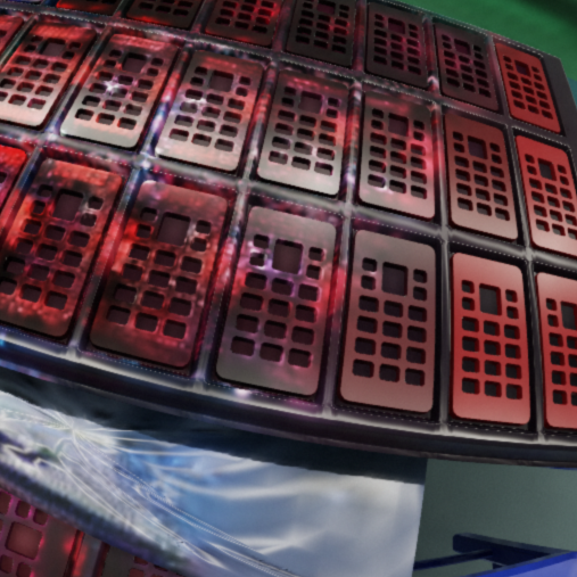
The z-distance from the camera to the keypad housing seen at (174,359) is 25.0 cm.
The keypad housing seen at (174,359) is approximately 5.2 cm in width.
